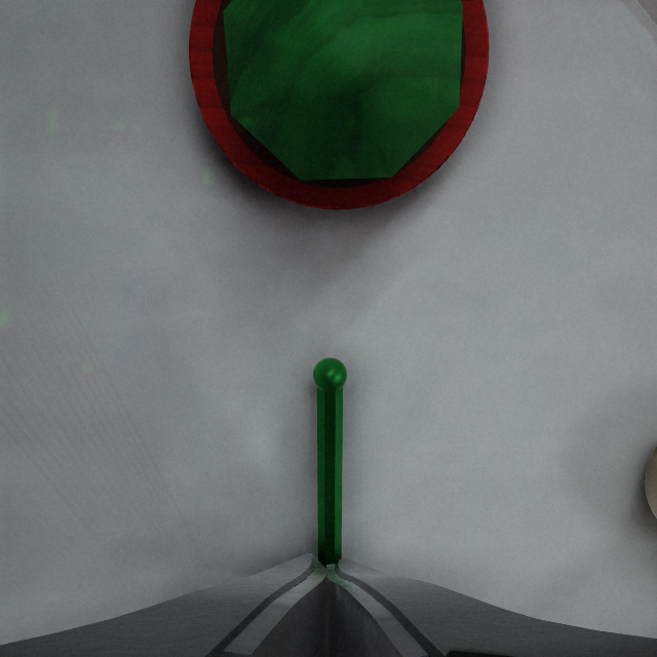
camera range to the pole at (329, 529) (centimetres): 11.5
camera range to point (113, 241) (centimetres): 10.6
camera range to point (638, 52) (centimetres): 9.7
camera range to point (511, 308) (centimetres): 11.1
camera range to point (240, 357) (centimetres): 11.4
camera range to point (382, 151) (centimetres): 6.5
